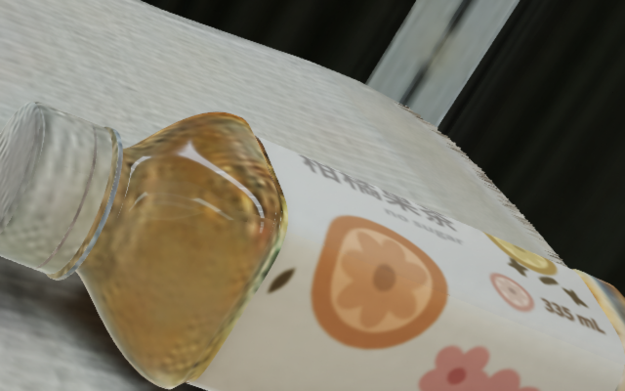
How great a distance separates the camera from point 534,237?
707 millimetres

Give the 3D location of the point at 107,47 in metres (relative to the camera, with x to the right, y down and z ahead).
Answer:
(-0.073, -0.053, 0.621)

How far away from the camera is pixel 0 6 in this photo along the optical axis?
596mm

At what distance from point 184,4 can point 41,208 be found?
25.30 inches

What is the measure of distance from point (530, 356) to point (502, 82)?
22.53 inches

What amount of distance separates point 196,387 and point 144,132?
14.4 centimetres

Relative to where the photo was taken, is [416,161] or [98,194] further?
[416,161]

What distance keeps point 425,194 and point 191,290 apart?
0.270m

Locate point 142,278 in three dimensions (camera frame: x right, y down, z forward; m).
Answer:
(-0.041, 0.020, 0.421)

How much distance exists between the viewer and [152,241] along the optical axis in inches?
16.49

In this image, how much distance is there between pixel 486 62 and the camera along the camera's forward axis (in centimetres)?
101.2

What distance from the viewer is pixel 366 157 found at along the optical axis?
26.65 inches

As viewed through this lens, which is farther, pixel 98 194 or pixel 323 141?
pixel 323 141

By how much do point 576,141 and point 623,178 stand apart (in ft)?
0.118

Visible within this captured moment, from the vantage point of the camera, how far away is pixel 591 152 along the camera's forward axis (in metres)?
1.021

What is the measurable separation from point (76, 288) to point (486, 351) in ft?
0.357

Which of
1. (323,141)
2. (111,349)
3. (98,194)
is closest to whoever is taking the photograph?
(98,194)

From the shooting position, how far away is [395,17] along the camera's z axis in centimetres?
101.8

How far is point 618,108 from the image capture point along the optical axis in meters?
1.011

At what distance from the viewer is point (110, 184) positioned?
0.417 meters

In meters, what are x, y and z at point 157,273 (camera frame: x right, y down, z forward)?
(-0.037, 0.019, 0.420)

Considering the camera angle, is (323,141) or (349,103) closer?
(323,141)

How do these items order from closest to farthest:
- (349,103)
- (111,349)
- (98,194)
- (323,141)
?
(98,194) < (111,349) < (323,141) < (349,103)
